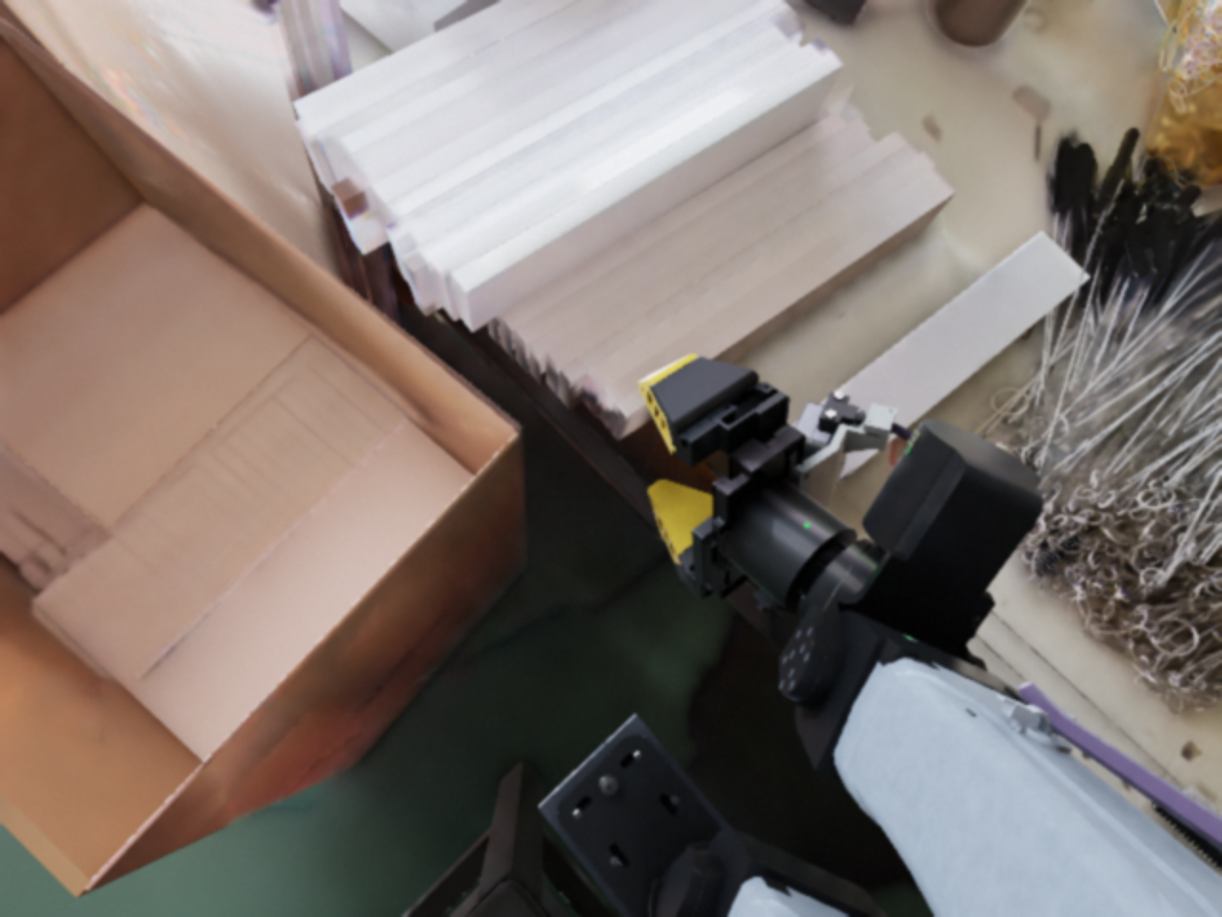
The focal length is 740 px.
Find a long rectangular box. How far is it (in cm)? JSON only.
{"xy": [976, 331], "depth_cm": 55.1}
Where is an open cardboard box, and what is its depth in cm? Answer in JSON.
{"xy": [60, 747], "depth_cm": 57.3}
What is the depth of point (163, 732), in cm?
71.5
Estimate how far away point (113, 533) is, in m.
0.783
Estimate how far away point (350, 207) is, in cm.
44.6
